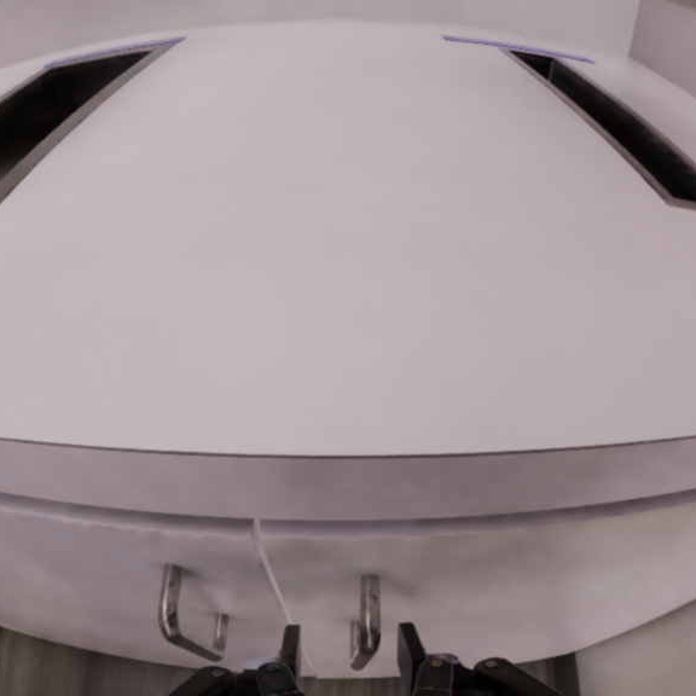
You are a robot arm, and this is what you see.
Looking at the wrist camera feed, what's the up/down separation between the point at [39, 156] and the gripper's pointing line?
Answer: up 0.241 meters
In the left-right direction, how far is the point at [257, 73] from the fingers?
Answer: left 0.059 meters
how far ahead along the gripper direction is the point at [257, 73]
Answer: 0.086 meters
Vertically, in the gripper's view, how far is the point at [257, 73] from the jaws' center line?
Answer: up 0.341 meters
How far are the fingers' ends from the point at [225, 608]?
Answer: 0.081 meters
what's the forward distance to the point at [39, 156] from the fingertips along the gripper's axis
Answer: 0.014 meters
